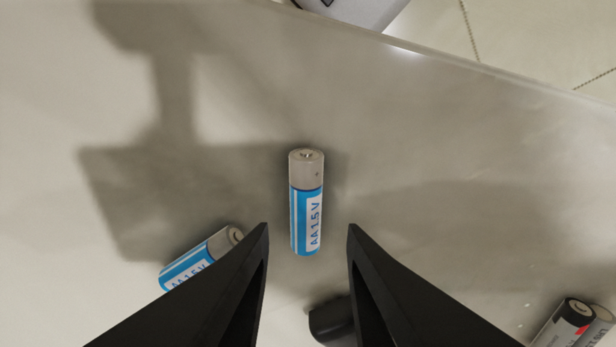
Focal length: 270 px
**Question:** How far left or right of the fingertips is the spot at (421, 262)?
**Answer:** right: 2.4 inches

**Question:** Where do I need to move, side to side and up and down, to be pointing at the gray battery at pixel (573, 311)?
**Answer:** right: 5.9 inches, down: 2.5 inches

**Question:** How far are the tips of the gripper jaws from the spot at (415, 60)?
**Answer:** about 3.1 inches

**Question:** Given the gripper's current pointing direction, how far ahead of the fingertips is the gray battery at pixel (573, 311)?
**Answer:** about 0.3 inches

